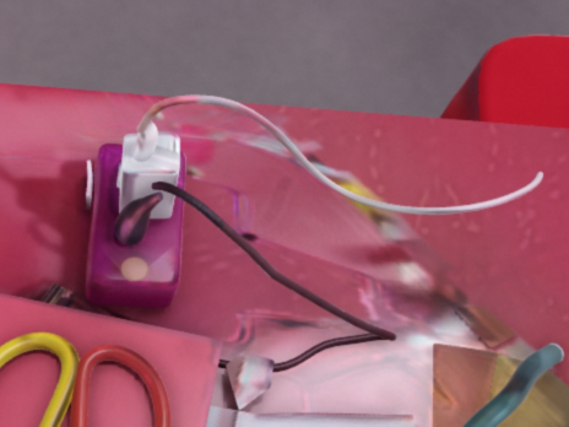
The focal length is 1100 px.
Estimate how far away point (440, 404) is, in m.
0.668
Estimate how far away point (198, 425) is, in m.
0.625
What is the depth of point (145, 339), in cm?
65.1
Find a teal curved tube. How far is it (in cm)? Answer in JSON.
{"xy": [508, 403], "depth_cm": 63.2}
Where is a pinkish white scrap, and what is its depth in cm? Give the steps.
Pixel: (254, 368)
Edge pixels: (231, 388), (270, 359)
Size in the image = sqrt((270 - 231)^2 + (388 - 359)^2) = 49 px
Real size ≈ 3.0 cm
Distance = focal length * real size / size in the image = 1100 * 3.0 / 49 = 67.3 cm
